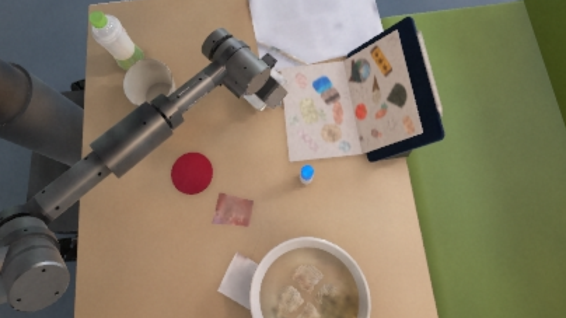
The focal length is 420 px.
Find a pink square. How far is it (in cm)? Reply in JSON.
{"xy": [230, 205], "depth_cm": 89.1}
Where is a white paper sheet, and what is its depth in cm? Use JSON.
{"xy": [334, 25], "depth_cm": 99.5}
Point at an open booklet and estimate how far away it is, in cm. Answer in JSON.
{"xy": [376, 101], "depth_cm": 87.4}
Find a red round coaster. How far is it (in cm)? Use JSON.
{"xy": [187, 177], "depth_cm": 91.6}
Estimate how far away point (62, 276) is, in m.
0.444
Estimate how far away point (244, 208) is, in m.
0.886
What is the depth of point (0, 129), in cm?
86.5
